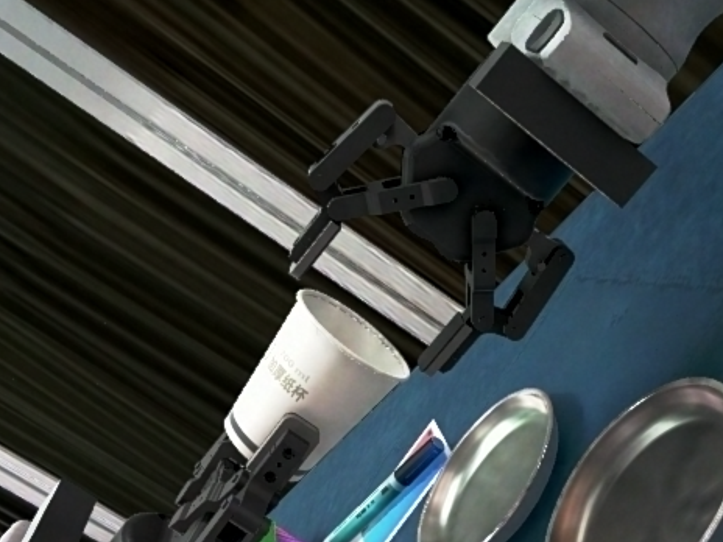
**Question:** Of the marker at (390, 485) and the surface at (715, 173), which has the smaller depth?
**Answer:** That would be the surface at (715, 173).

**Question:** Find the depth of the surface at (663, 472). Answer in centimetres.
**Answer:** I'd estimate 51.8 centimeters.

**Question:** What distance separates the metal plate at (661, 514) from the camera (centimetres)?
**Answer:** About 49.7 centimeters.

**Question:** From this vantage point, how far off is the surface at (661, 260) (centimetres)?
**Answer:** I'd estimate 67.5 centimeters.

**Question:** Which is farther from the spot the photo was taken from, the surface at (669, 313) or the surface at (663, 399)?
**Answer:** The surface at (669, 313) lies farther out.

